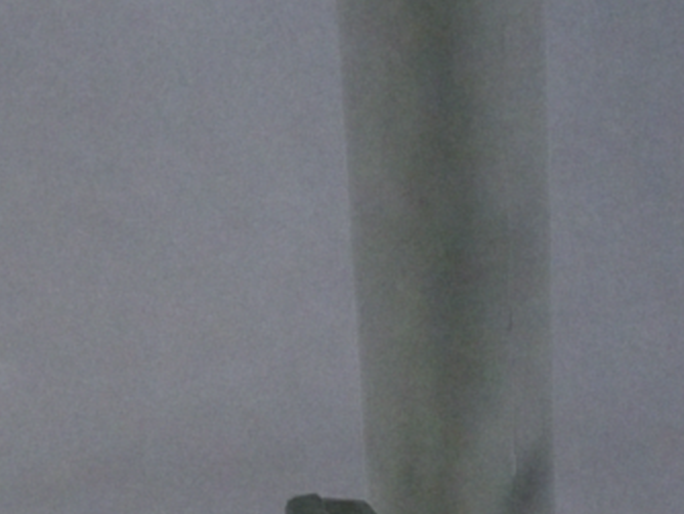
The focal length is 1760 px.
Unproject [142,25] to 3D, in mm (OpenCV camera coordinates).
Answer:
(-59, -69, 519)

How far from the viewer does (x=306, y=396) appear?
0.568 m

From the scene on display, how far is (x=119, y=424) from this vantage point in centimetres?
56.8

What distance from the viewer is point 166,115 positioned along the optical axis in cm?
53.0

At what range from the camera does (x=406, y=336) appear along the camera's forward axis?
7.94 inches

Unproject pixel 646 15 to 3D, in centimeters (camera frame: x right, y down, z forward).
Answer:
(9.0, -7.1, 52.7)

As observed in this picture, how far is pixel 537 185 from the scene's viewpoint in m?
0.199

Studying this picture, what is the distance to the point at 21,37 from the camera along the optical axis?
518 millimetres

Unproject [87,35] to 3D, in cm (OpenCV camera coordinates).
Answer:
(-7.6, -6.6, 51.9)

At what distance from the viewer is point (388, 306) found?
0.202 metres

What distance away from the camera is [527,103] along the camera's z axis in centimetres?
19.4

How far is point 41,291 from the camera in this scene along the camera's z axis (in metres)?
0.549
